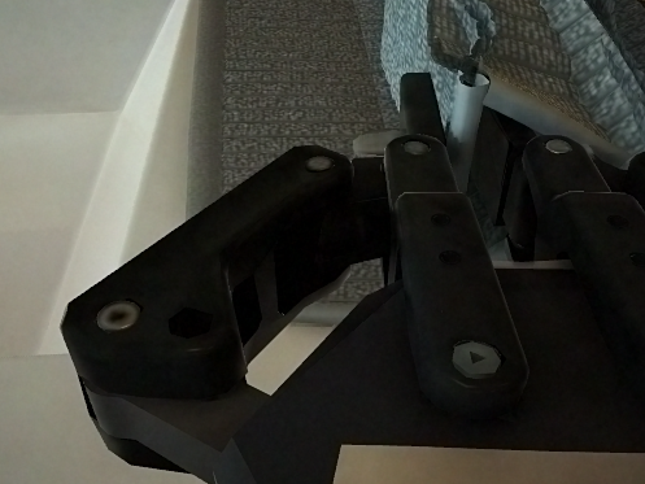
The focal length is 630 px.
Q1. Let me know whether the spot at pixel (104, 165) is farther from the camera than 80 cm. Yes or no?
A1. No

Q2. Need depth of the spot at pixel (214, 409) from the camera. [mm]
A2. It's roughly 82 mm from the lens.

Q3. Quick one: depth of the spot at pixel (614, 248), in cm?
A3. About 8.7 cm.

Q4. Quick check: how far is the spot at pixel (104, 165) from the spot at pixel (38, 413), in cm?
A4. Looks like 30.2 cm.

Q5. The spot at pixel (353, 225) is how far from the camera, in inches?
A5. Looks like 4.7 in.

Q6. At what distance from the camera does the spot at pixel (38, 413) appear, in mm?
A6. Around 175 mm.

